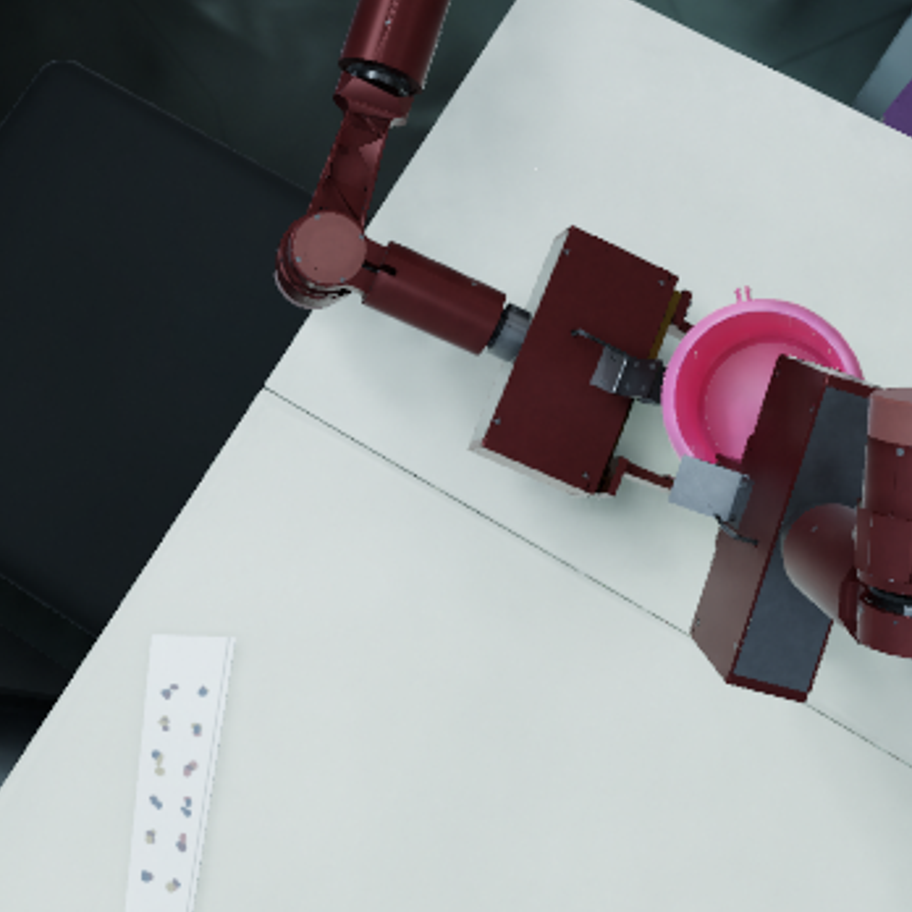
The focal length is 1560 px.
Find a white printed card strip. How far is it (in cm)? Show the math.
Position in the image: (174, 740)
Edges: (136, 781), (211, 793)
Size in the image = sqrt((211 - 136)^2 + (793 - 781)^2) = 76 px
Actual size: about 5.5 cm
Distance from the camera = focal length * actual size / size in the image = 1560 * 5.5 / 76 = 112.9 cm
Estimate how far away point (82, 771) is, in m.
1.099
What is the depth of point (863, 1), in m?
1.986
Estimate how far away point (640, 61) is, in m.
1.208
